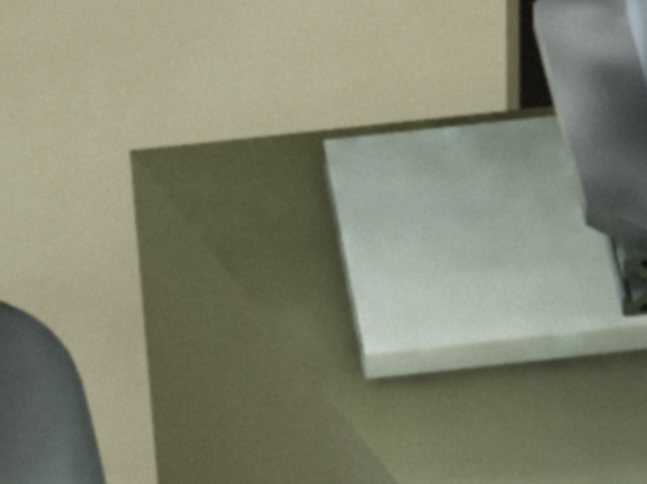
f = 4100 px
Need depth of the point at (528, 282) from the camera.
Looks like 1.34 m.
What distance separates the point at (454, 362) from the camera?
Maybe 1.32 m.
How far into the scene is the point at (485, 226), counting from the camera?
1.36 m, roughly.
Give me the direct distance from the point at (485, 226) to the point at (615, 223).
0.32 m or so.
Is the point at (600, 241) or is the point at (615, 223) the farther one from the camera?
It would be the point at (600, 241).
